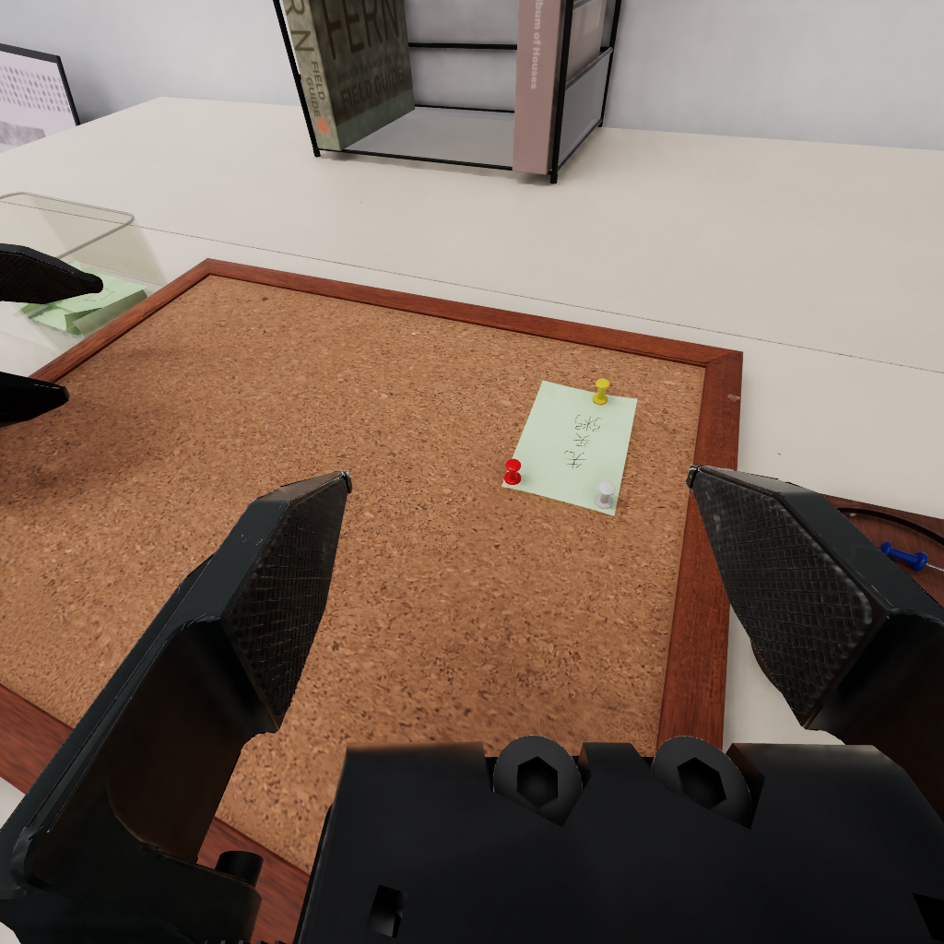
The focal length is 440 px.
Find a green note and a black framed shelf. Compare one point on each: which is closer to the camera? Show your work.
Green note: at (571, 445), depth ≈ 21.6 cm
Black framed shelf: at (491, 129), depth ≈ 54.4 cm
Comparison: 21.6 < 54.4
Closer to the camera: green note
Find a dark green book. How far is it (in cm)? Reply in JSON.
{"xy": [339, 58], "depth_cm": 47.7}
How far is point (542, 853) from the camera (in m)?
0.023
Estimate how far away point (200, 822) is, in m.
0.060
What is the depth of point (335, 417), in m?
0.239
